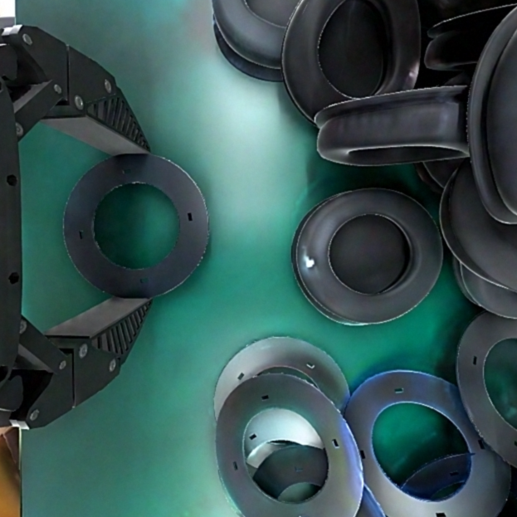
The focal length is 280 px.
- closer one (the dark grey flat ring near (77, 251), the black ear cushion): The black ear cushion.
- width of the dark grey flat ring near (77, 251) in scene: 9.6 cm.
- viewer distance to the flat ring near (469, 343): 18.0 cm.
